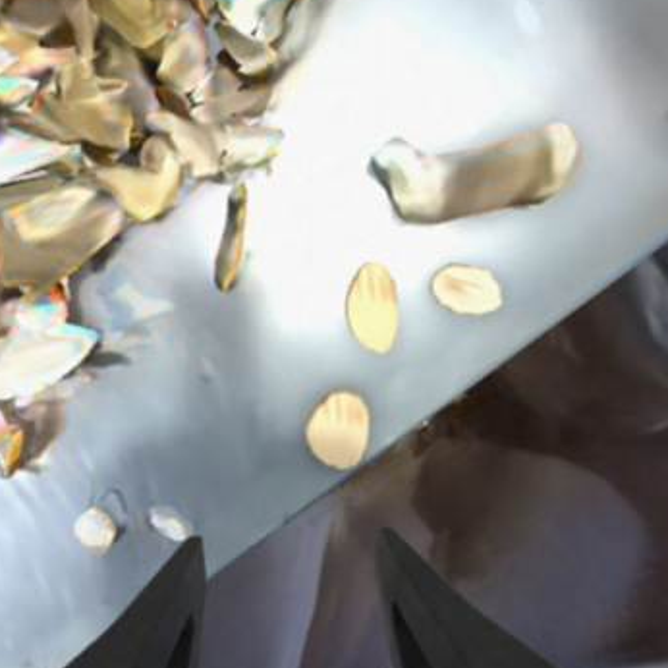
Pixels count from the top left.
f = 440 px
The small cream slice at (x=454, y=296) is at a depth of 16.4 cm.
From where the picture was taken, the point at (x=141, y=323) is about 15.6 cm away.
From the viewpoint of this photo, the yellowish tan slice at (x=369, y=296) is 16.0 cm away.
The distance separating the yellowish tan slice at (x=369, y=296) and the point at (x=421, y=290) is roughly 2.0 cm.
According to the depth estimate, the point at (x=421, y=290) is 16.5 cm from the camera.
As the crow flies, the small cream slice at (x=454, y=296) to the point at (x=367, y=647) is 38.1 cm.
